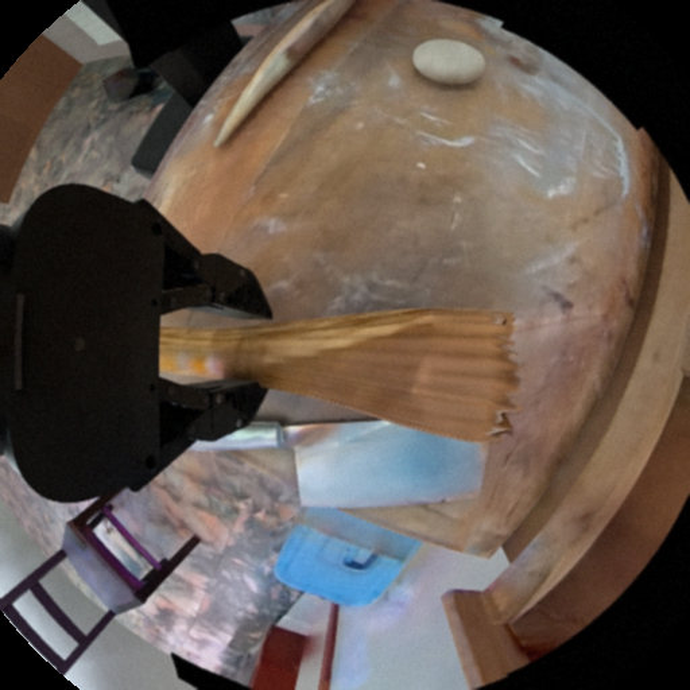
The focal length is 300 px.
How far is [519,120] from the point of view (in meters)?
0.204

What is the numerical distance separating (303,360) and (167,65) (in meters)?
0.737

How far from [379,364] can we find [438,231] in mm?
147

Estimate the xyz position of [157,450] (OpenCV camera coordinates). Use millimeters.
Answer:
(-56, 31, 73)

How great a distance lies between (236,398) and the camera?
0.148 m

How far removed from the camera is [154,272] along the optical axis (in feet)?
0.237

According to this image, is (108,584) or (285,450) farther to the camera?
(108,584)

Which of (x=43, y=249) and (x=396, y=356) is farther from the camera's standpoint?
(x=396, y=356)

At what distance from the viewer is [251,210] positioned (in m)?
0.238

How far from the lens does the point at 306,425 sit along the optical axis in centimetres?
24.6

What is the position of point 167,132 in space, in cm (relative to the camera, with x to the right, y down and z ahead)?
(-50.9, -60.9, 60.1)

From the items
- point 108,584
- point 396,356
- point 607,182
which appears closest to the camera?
point 396,356

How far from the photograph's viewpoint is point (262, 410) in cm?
25.5

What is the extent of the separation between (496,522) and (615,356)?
21.2cm

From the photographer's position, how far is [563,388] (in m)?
0.228

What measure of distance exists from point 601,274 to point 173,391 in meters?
0.347

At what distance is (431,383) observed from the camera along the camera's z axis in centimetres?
12.9
